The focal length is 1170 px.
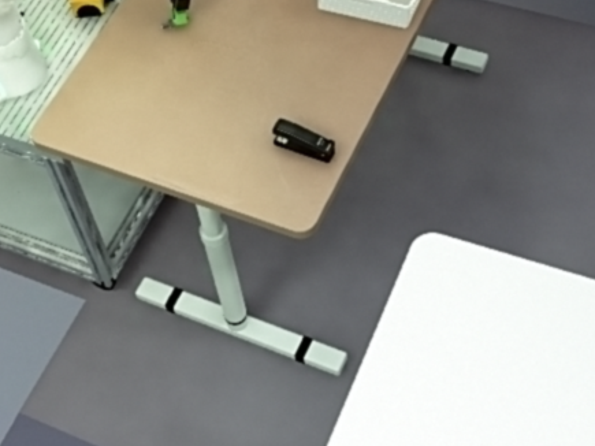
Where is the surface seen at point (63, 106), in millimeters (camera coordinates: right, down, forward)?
(-464, -232, 2291)

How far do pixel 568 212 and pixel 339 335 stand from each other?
2.167 feet

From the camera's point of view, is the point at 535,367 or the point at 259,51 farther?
the point at 259,51

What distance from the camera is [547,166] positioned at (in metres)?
3.06

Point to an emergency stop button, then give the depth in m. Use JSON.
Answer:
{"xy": [89, 4], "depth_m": 2.558}

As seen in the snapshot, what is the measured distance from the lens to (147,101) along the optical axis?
2278 millimetres

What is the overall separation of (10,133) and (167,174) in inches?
17.72

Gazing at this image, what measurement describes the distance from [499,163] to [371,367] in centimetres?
126.1

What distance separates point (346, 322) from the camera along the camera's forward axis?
2.86m

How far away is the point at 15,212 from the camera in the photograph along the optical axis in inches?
115.99

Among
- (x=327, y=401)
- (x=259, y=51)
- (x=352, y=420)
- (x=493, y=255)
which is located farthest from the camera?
(x=327, y=401)

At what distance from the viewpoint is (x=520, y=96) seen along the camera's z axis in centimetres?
319.1

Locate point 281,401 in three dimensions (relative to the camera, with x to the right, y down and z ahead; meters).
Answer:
(-0.040, 0.416, 2.760)

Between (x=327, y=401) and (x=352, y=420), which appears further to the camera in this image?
(x=327, y=401)

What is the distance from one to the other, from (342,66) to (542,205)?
92.3 cm

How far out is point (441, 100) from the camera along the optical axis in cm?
320.7

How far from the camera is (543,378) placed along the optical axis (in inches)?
75.35

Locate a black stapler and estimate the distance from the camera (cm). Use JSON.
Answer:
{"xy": [286, 140], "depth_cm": 218.2}

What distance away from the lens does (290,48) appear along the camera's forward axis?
7.615ft
